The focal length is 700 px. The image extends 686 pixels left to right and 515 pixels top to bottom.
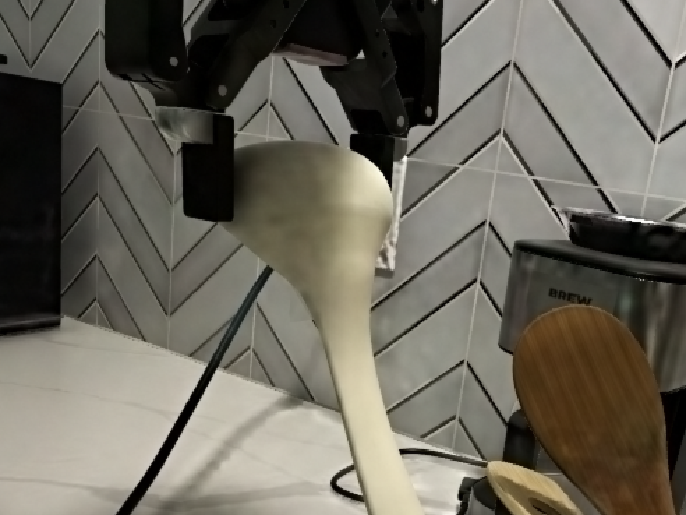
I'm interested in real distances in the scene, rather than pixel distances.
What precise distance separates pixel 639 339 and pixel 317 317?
0.256 meters

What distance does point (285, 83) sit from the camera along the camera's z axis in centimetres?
84.4

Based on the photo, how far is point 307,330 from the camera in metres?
0.845

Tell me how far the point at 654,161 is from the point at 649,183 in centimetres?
1.9

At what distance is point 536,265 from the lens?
48.2 cm

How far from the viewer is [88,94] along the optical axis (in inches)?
41.41

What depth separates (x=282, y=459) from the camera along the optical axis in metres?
0.681

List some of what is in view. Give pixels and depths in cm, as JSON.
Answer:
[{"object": "cream cooking utensil", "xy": [299, 210], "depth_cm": 27.0}]

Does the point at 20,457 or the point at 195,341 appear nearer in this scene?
the point at 20,457

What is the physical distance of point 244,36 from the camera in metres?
0.259

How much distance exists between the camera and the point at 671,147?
0.586 metres

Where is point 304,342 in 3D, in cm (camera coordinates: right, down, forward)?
(-4.2, 10.5, 84.9)

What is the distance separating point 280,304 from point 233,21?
61.9 cm

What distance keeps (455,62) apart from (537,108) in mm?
101

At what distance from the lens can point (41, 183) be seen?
1.000 metres

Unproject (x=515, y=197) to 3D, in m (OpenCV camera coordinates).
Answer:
(0.170, -0.057, 0.677)

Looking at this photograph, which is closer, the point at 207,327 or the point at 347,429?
the point at 347,429
